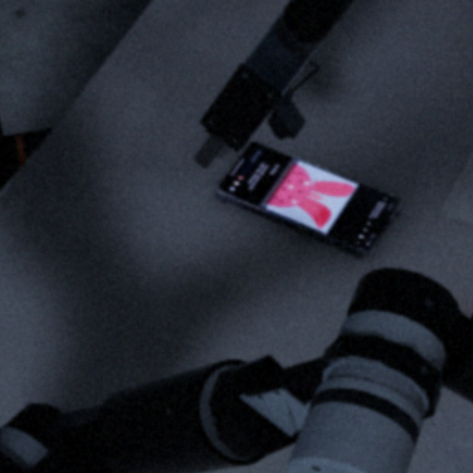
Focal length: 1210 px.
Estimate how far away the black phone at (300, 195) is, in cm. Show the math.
True size ≈ 16.8 cm
Opposite edges: (231, 166), (386, 231)
Size in pixels = sqrt((386 - 231)^2 + (231 - 166)^2) = 168 px
Distance = focal length * true size / size in pixels = 1210 * 16.8 / 168 = 121.0 cm
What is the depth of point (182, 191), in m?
1.19
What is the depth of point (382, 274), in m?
0.61
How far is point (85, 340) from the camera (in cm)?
109.0
